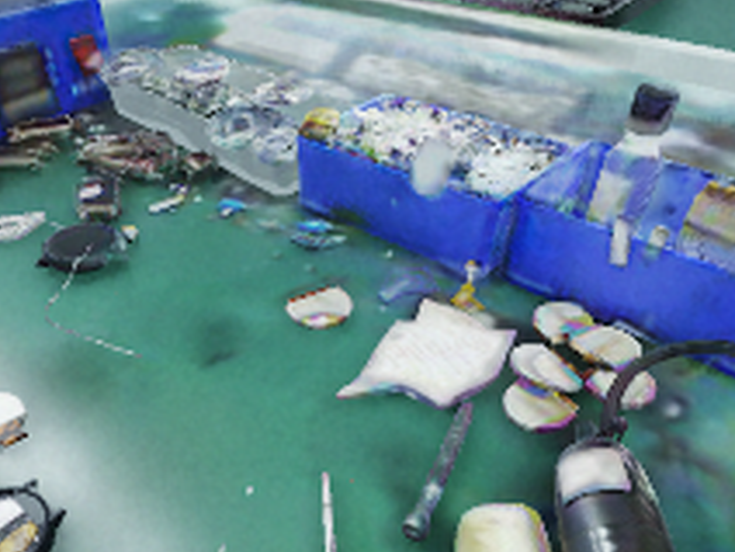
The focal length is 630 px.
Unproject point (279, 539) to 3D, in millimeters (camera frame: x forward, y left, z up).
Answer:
(232, 35, -103)

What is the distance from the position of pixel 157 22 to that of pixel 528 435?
0.716 m

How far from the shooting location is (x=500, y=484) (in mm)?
261

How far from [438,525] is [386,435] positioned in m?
0.049

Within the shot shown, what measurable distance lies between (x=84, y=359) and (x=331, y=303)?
0.131m

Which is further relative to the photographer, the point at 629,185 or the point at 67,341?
the point at 629,185

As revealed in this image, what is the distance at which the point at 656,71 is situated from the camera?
681mm

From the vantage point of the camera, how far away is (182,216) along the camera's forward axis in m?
0.425

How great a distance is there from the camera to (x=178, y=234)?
407 millimetres

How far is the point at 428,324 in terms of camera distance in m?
0.340

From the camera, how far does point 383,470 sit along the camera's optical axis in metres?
0.263

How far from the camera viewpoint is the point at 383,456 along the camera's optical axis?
26.9 cm

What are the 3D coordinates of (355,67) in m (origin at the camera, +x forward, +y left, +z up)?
(0.680, 0.018, 0.207)

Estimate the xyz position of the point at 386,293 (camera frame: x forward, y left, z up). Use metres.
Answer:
(0.362, -0.008, -0.012)

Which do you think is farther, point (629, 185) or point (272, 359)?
point (629, 185)

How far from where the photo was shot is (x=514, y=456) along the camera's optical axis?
274 millimetres

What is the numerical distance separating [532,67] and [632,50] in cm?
9.6

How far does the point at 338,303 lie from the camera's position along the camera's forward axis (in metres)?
0.348

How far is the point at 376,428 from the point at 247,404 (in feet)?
0.201

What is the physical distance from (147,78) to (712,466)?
48.5cm
